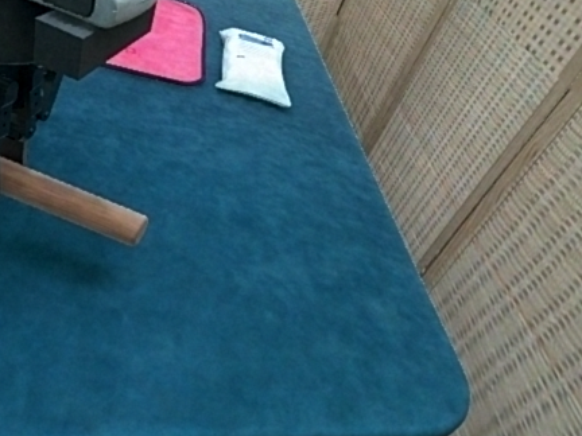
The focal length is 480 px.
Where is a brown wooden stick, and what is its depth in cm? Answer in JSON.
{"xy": [103, 213], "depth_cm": 36.0}
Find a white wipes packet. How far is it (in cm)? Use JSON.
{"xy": [244, 54], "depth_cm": 73.6}
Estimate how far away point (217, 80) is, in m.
0.712
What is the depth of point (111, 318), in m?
0.369
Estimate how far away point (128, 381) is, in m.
0.338
